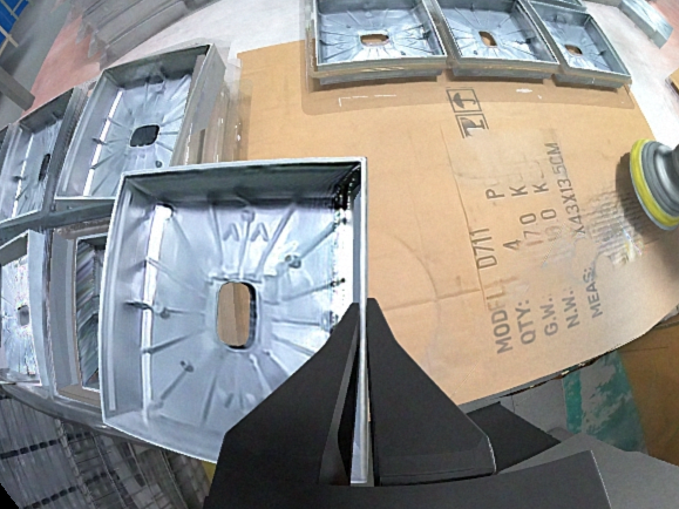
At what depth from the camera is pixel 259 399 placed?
0.135 meters

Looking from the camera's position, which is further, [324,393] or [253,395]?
[253,395]

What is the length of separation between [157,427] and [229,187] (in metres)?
0.129

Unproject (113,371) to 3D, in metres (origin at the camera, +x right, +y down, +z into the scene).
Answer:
(-0.118, 0.063, 0.127)

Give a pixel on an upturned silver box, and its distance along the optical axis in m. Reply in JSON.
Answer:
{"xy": [638, 4], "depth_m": 0.278}

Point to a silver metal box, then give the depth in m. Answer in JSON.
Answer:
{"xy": [21, 248], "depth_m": 0.200}

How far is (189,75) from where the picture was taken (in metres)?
0.220

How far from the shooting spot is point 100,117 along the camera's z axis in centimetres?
21.8

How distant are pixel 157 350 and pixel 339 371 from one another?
123 millimetres

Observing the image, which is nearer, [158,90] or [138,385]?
[138,385]

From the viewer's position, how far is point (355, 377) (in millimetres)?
105

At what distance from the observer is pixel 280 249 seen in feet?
0.486

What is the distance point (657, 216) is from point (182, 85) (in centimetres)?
49.5

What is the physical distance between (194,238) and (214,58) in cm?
15.2

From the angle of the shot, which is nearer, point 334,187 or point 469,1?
point 334,187

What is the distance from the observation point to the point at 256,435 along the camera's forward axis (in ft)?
0.167

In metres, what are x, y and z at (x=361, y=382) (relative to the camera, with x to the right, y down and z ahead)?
(0.007, 0.047, 0.107)

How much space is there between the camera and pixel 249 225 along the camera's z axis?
152mm

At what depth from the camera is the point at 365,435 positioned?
10.3 cm
